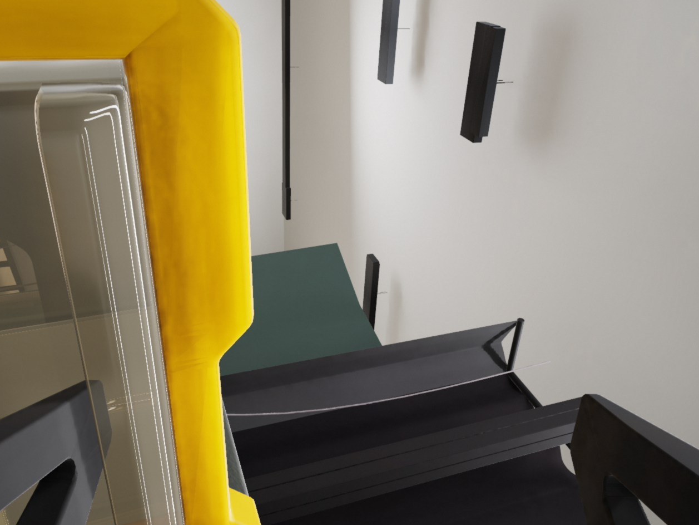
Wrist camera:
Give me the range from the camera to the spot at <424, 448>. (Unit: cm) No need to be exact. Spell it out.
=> one hundred fifty-six centimetres
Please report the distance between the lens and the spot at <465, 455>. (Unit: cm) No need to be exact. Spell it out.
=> one hundred fifty-six centimetres
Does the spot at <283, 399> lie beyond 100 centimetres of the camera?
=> yes
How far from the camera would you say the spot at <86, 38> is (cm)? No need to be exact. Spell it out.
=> ten centimetres
